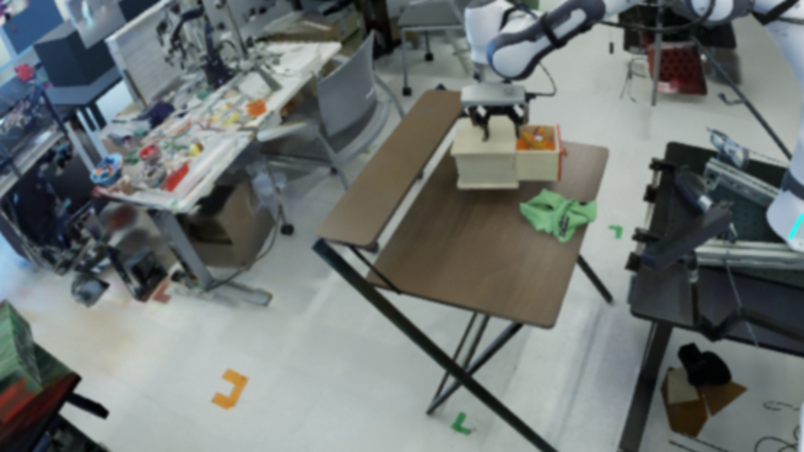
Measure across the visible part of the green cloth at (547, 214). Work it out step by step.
Real span ≈ 15.6 cm
Endpoints: (520, 208), (583, 223)
Span in pixels = √((583 − 520)² + (223 − 208)²) = 65 px
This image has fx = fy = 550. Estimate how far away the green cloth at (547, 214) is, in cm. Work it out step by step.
Distance from the camera = focal length × real span ÷ span in pixels = 550 × 15.6 ÷ 65 = 132.0 cm
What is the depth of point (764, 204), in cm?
115.5
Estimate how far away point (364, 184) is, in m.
1.293
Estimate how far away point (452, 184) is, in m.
1.443
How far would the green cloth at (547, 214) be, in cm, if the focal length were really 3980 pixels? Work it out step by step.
Distance from the camera = focal length × real span ÷ span in pixels = 3980 × 15.6 ÷ 65 = 955.2 cm
